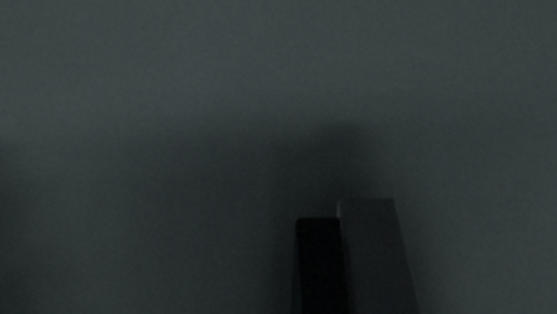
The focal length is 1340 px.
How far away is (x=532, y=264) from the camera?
12.1 centimetres

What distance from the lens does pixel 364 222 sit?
0.091 metres

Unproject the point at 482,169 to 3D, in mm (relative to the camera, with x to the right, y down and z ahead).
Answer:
(18, 1, 120)

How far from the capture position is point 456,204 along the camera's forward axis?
0.120 metres

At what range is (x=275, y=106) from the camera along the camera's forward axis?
0.387 feet

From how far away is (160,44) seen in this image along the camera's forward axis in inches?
4.59

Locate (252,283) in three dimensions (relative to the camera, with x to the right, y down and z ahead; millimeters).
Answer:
(-2, 11, 120)

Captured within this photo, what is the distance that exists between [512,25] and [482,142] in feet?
0.034

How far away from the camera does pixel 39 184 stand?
11.8cm

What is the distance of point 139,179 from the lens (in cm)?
11.8

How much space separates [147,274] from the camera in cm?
12.0

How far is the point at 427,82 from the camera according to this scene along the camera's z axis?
0.118 metres

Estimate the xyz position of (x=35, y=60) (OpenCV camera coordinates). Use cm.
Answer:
(-2.1, -0.8, 11.6)
